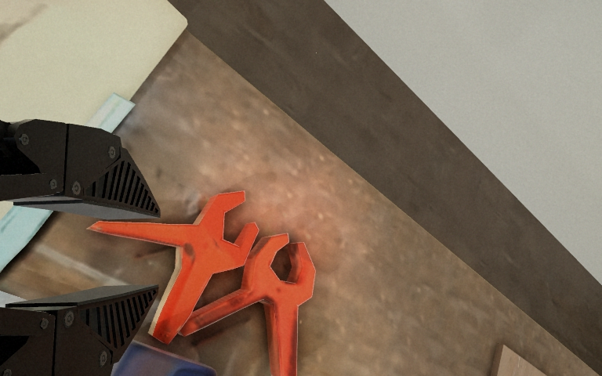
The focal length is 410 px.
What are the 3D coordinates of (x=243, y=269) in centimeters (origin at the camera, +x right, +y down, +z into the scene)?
(-4.8, 6.8, 33.6)

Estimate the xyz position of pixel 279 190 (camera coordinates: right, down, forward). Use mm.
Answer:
(-19, 2, 366)

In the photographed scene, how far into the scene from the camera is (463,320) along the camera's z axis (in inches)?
18.27

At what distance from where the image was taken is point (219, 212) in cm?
31.3

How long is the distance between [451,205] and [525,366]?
1.179 meters

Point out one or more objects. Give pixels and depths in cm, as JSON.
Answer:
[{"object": "orange clamp", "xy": [177, 304], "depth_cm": 28.4}]

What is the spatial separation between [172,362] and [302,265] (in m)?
0.130

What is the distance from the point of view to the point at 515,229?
1.830 m

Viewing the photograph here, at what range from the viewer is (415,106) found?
63.10 inches

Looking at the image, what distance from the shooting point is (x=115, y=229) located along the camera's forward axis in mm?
276

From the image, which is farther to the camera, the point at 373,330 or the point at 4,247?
the point at 373,330

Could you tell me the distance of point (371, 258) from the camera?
408 mm

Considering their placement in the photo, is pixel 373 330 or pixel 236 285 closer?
pixel 236 285

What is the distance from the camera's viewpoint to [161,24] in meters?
0.326

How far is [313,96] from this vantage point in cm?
133.7

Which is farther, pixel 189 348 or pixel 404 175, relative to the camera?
pixel 404 175

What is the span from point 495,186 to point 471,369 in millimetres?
1515

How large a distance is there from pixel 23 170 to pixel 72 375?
0.217 feet
